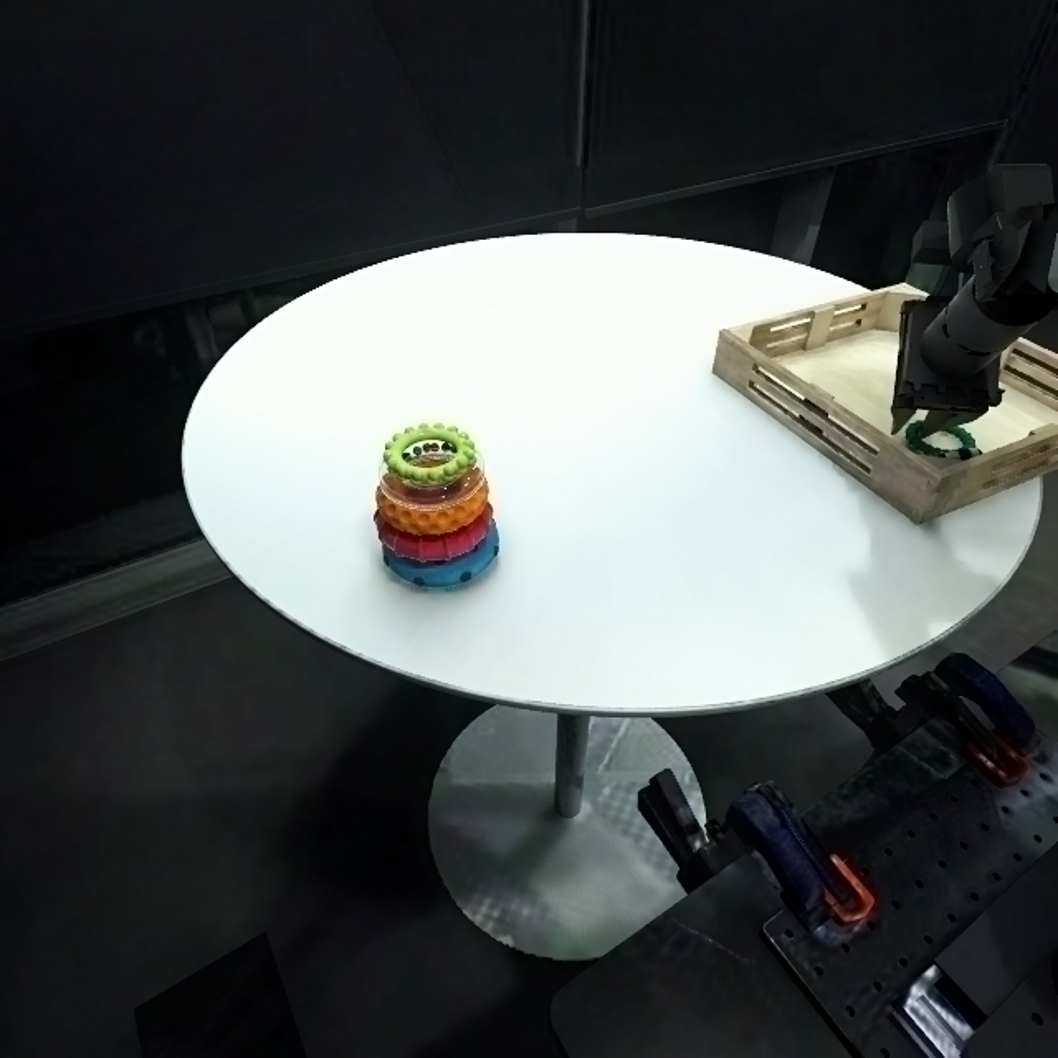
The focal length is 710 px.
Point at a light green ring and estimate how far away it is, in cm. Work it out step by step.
Pixel: (424, 475)
Edge pixels: (383, 458), (474, 450)
Span in the image = √((474 − 383)² + (458 − 450)²) = 91 px
Real span ≈ 6.7 cm
Distance = focal length × real span / span in the image = 710 × 6.7 / 91 = 52.3 cm
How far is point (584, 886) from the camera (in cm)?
139.8
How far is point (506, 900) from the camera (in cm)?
138.1
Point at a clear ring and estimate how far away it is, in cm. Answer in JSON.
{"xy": [453, 496], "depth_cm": 51.4}
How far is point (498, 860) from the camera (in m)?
1.438
